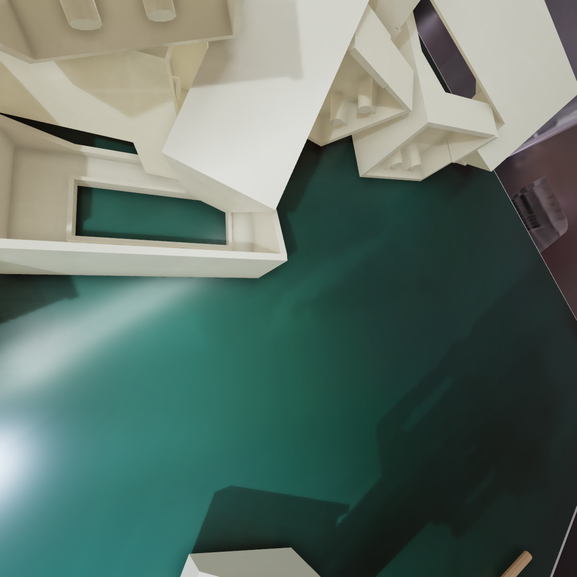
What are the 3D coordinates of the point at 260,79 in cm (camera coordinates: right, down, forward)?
(-0.8, -5.7, 7.9)

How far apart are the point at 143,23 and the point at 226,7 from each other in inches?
0.77

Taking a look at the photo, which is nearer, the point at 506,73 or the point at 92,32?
the point at 92,32

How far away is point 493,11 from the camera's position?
0.123 metres

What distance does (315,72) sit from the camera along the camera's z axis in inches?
3.21

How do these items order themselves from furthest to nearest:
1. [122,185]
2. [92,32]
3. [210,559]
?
[122,185], [210,559], [92,32]

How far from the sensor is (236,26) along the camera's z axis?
0.066m

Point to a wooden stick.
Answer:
(521, 560)

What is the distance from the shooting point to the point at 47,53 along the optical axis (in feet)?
0.215

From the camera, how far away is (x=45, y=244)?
0.074 metres

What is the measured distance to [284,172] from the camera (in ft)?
0.270

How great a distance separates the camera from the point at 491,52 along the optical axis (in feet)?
0.431

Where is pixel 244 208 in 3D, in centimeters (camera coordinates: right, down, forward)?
(-1.5, -2.7, 9.8)

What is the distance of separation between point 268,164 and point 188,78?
7.7 centimetres

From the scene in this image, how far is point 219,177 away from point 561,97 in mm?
181

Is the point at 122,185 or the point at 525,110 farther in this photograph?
the point at 525,110

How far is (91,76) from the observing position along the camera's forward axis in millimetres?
78
